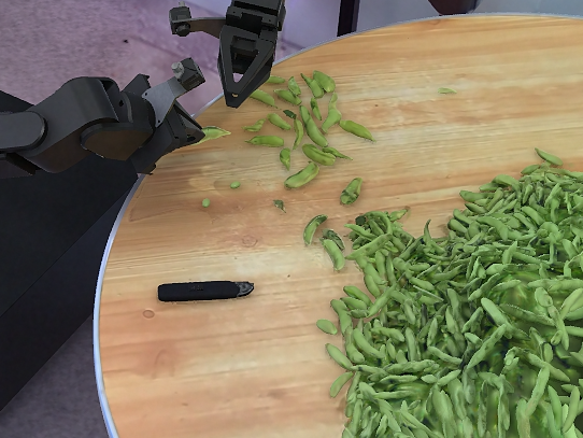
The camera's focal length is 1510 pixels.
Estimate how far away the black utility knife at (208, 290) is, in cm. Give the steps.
True size ~ 10.9 cm
Edge pixels: (158, 293), (253, 288)
Apparent size = sqrt((253 - 158)**2 + (293 - 288)**2) = 95 px
Depth = focal length * true size / apparent size = 1510 * 10.9 / 95 = 173.3 cm
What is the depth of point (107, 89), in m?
1.698
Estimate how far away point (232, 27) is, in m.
1.859
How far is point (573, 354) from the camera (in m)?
1.585
